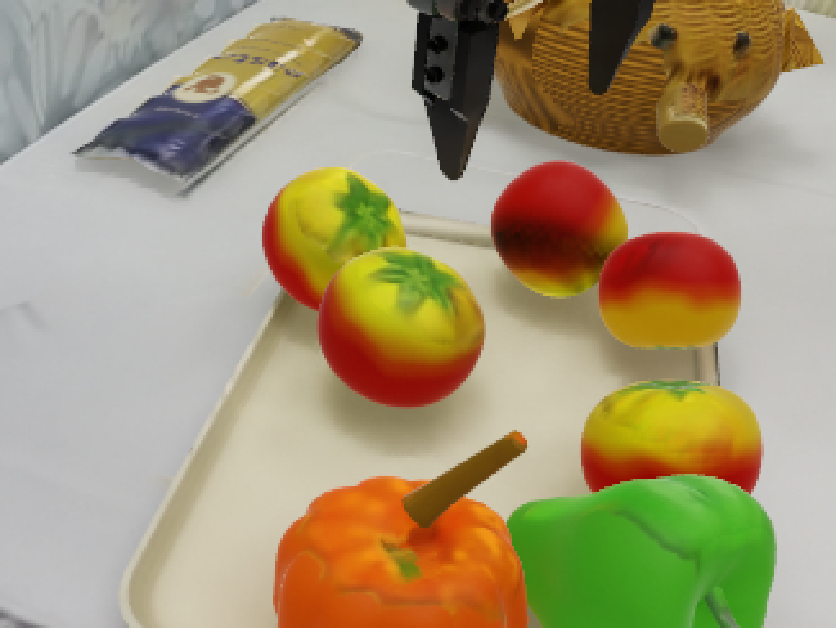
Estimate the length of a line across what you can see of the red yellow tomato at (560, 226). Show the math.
True span ≈ 6.6 cm
Edge pixels: (512, 275), (604, 183)
Span in pixels = sqrt((604 - 512)^2 + (275 - 183)^2) = 130 px
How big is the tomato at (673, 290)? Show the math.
True span ≈ 6.7 cm
Edge pixels: (599, 290), (740, 290)
Span in pixels = 740 - 599 = 141 px
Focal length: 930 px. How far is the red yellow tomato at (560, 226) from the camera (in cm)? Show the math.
Depth = focal length * true span / span in pixels = 930 * 6.6 / 130 = 47.2 cm
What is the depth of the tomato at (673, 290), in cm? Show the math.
Depth = focal length * true span / span in pixels = 930 * 6.7 / 141 = 44.2 cm
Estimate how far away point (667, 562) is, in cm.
25.4
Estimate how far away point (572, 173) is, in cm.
46.3
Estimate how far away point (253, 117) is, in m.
0.606
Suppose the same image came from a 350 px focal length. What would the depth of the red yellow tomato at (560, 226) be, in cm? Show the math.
Depth = focal length * true span / span in pixels = 350 * 6.6 / 130 = 17.8 cm
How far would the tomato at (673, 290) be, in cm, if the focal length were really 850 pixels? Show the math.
Depth = focal length * true span / span in pixels = 850 * 6.7 / 141 = 40.4 cm
